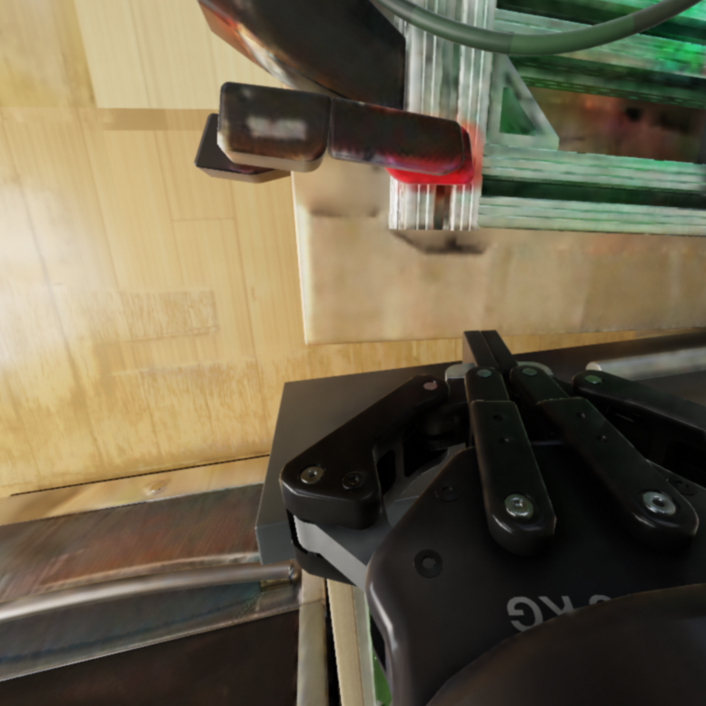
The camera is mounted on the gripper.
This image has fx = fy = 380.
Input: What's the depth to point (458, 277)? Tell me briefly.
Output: From where the picture was taken, point (458, 277) is about 21.7 cm away.
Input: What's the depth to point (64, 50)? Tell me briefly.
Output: From where the picture was taken, point (64, 50) is about 78.2 cm away.
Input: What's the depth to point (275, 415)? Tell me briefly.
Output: From where the picture was taken, point (275, 415) is about 107.6 cm away.
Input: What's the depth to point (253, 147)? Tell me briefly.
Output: From where the picture was taken, point (253, 147) is about 12.8 cm away.
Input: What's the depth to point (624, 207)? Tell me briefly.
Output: From where the picture was taken, point (624, 207) is about 17.4 cm away.
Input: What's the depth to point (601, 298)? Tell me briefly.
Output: From where the picture was taken, point (601, 298) is about 23.1 cm away.
